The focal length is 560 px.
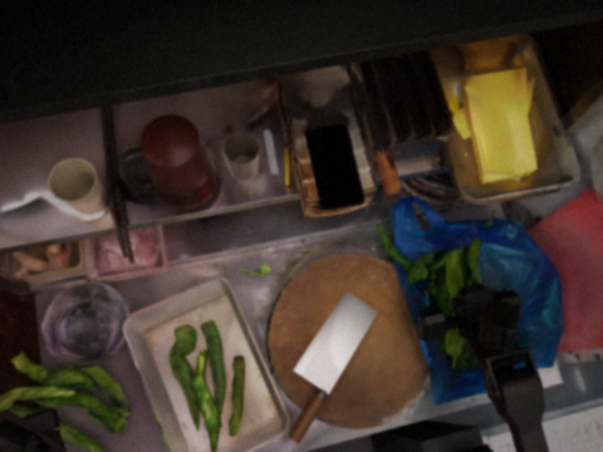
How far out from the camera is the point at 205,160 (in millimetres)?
971

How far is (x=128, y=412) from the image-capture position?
1.25 m

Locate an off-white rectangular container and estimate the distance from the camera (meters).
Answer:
(259, 421), 1.270 meters

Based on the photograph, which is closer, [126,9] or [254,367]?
[126,9]

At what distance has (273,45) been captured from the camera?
2.511 feet

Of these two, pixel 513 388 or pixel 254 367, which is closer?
pixel 513 388

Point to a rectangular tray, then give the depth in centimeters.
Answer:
(549,162), 110.5 centimeters

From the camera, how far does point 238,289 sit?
1361mm

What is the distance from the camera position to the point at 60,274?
127.0 cm

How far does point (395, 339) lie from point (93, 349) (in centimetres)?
68.4

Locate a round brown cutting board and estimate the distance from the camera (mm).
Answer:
[368,398], 1204 mm

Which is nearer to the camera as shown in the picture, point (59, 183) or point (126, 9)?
point (126, 9)

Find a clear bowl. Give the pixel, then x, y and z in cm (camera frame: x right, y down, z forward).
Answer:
(91, 312), at (-48.8, 20.0, 132.9)

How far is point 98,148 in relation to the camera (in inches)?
43.18

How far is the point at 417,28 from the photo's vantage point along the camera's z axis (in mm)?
783

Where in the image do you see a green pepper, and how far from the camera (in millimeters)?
[109,383], 1254 millimeters

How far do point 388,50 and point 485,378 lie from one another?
51.8cm

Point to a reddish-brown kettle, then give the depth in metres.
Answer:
[172,153], 0.899 metres

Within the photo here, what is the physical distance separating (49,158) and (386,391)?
0.83 m

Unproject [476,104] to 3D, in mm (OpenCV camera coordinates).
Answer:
(343, -237, 1092)

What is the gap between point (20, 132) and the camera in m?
1.10

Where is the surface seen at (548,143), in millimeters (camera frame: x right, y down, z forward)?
(496, -165, 1117)

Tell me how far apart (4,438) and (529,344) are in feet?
3.42
